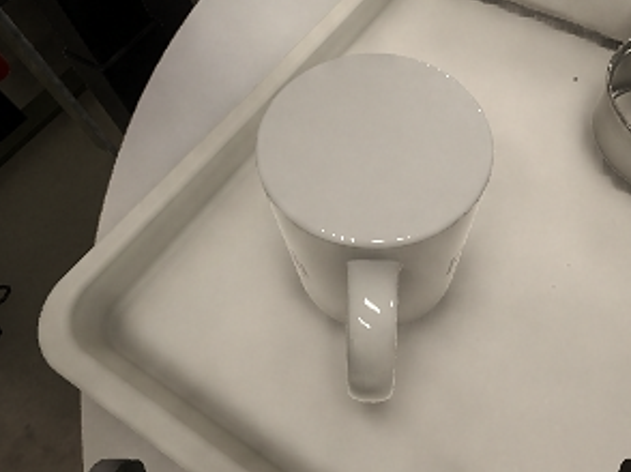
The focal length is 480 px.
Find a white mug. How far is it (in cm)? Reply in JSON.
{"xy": [389, 241], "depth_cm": 14.8}
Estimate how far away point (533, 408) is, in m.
0.218
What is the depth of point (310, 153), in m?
0.162
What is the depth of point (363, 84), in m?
0.175
